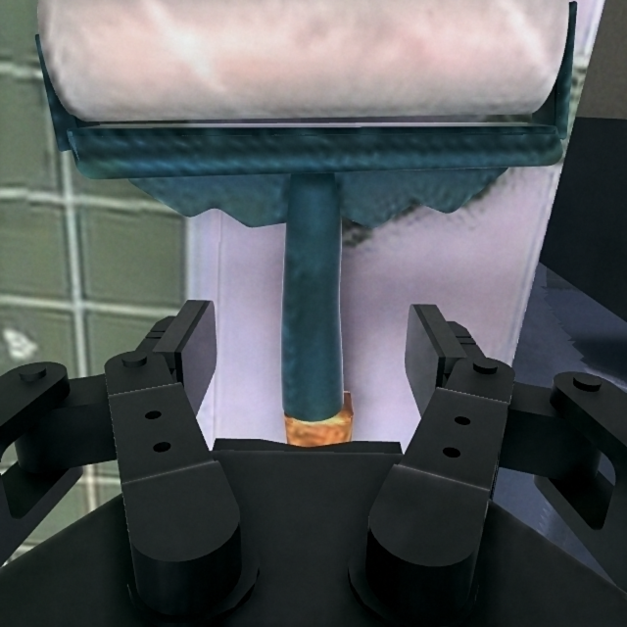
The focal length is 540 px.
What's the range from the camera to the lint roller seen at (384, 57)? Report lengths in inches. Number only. 6.4
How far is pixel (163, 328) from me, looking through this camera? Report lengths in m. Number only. 0.140
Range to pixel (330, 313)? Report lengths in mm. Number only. 211
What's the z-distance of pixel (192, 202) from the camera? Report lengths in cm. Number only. 19.8
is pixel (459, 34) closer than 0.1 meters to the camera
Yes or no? no
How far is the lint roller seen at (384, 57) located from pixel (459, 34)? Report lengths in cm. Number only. 2.3
